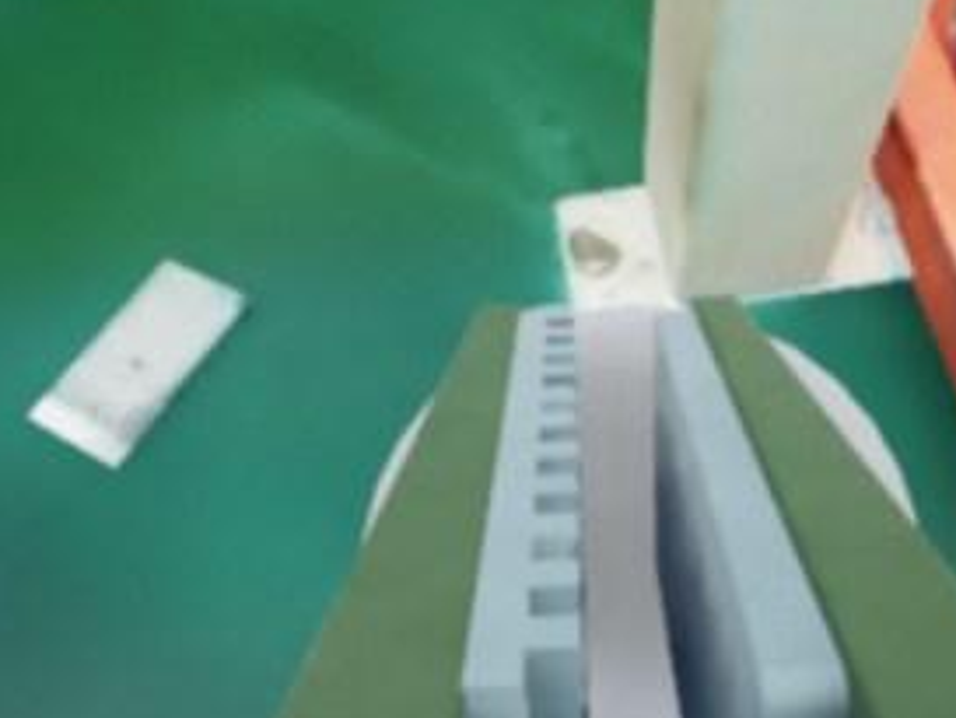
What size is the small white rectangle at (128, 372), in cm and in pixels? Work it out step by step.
Physical span ≈ 5.0 cm
Opposite edges: (73, 440), (206, 277)
Span in pixels = sqrt((206 - 73)^2 + (440 - 277)^2) = 210 px
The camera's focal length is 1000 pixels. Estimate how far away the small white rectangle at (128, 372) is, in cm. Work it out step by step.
Distance = focal length * physical span / span in pixels = 1000 * 5.0 / 210 = 23.8 cm
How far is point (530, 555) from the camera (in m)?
0.042
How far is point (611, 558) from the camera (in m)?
0.084
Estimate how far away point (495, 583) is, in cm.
3.9
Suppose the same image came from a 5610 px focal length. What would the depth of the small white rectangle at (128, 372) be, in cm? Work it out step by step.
Distance = focal length * physical span / span in pixels = 5610 * 5.0 / 210 = 133.6 cm
